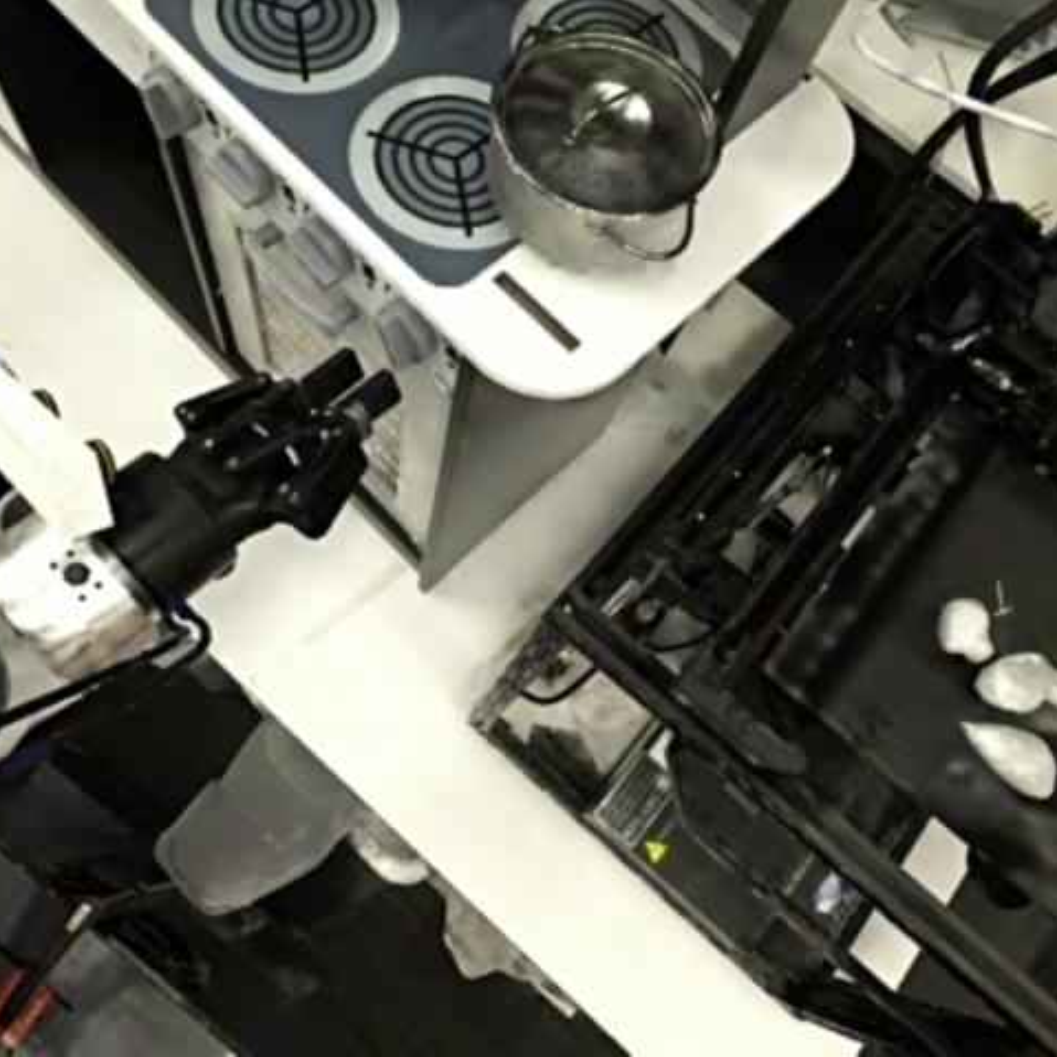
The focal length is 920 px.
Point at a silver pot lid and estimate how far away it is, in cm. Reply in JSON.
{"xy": [603, 133], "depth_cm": 47.3}
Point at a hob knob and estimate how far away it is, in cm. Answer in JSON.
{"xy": [396, 316], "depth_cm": 52.5}
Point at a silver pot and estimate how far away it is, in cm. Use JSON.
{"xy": [528, 212], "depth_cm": 47.1}
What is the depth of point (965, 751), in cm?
53.5
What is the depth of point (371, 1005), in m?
1.620
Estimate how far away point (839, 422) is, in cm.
65.0
